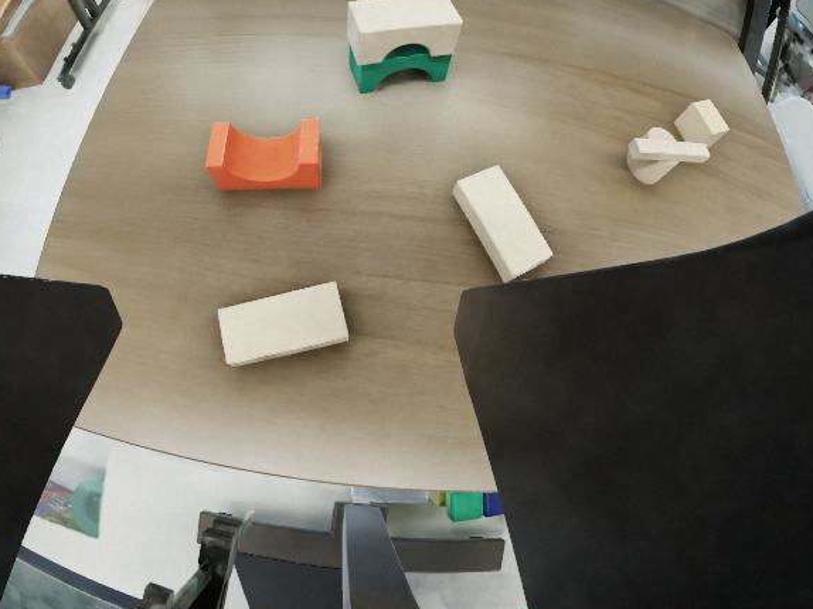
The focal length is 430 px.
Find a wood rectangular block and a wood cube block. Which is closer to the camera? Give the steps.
Wood rectangular block: at (244, 336), depth ≈ 20.0 cm
Wood cube block: at (704, 115), depth ≈ 23.7 cm
Compare the depths: 20.0 < 23.7
Closer to the camera: wood rectangular block
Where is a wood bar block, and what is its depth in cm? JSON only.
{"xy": [656, 152], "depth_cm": 21.0}
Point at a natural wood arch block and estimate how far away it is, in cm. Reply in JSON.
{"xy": [385, 33], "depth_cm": 21.4}
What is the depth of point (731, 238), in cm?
23.5
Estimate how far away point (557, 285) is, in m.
0.045
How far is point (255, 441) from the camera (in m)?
0.198
